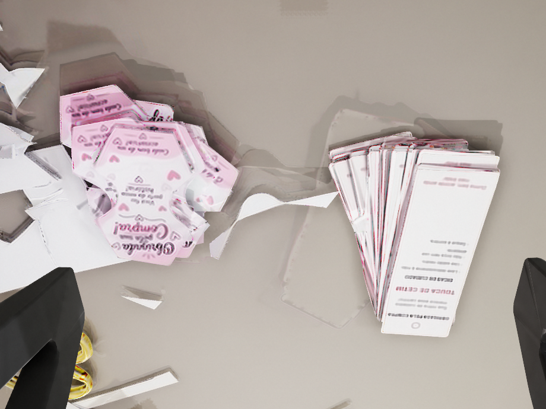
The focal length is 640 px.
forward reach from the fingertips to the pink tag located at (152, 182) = 17.4 centimetres
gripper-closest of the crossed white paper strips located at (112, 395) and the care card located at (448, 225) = the care card
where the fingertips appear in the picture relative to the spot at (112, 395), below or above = above
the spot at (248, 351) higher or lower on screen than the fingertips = lower
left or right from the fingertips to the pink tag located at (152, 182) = left
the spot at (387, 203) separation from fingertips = 21.7 centimetres
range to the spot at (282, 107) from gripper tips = 19.6 centimetres
